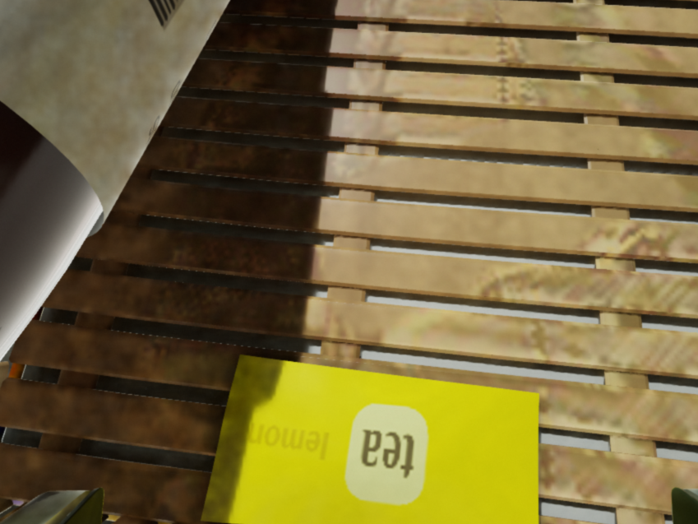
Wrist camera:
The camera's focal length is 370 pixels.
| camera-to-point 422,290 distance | 0.087 m |
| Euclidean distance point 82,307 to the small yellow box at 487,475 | 0.096 m |
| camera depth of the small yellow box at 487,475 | 0.073 m |
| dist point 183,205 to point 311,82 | 0.047 m |
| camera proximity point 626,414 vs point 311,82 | point 626,414 |
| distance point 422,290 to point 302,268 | 0.029 m |
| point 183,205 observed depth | 0.095 m |
